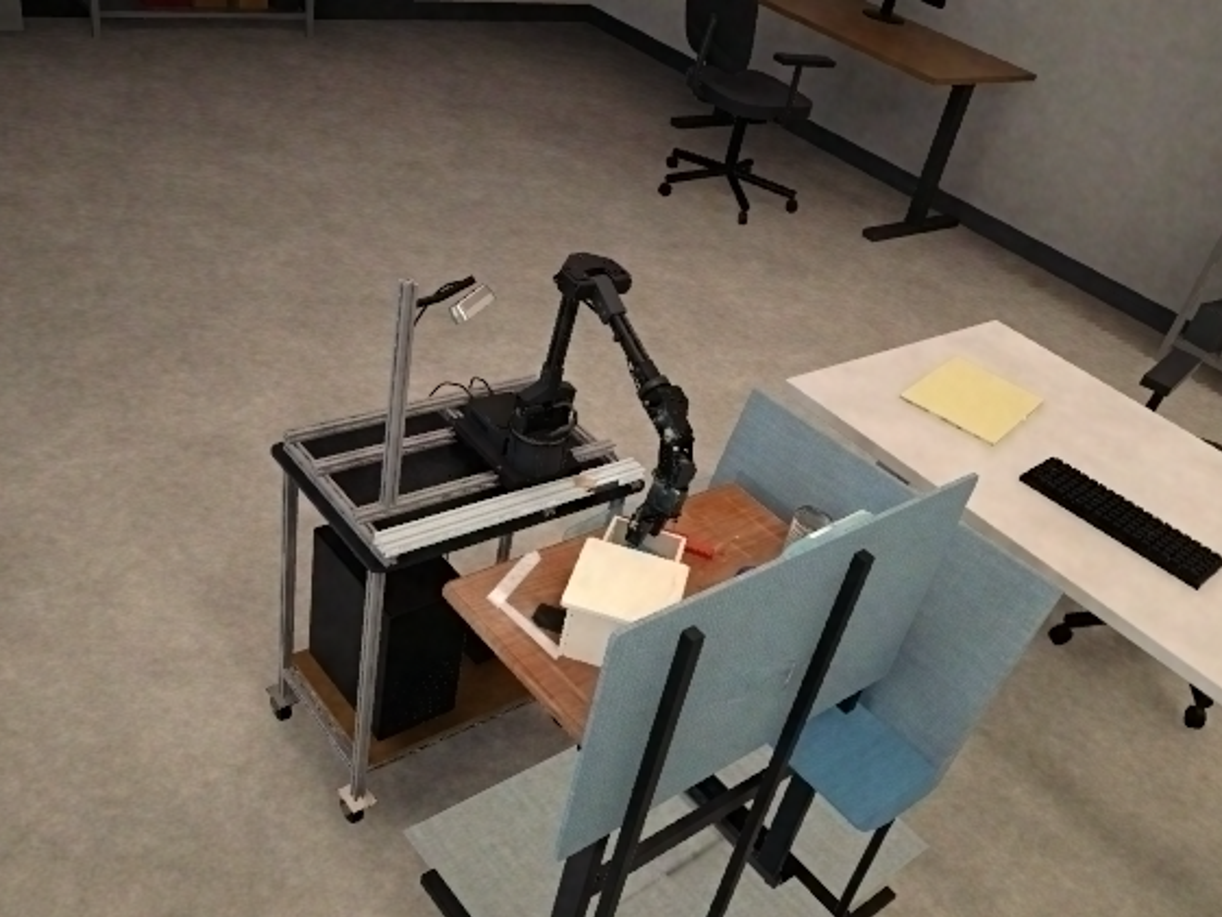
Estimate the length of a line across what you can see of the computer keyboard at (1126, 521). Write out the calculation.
Real span ≈ 35.5 cm
Edge pixels: (1036, 466), (1213, 575)
Span in the image = sqrt((1213 - 1036)^2 + (575 - 466)^2) = 208 px
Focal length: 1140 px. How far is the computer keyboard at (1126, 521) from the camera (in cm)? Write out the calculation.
Distance = focal length * real span / span in the image = 1140 * 35.5 / 208 = 194.6 cm
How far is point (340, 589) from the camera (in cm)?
193.9
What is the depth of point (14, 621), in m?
2.266
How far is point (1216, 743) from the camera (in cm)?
275.1
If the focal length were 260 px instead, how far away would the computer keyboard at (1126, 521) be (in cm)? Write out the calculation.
Distance = focal length * real span / span in the image = 260 * 35.5 / 208 = 44.4 cm
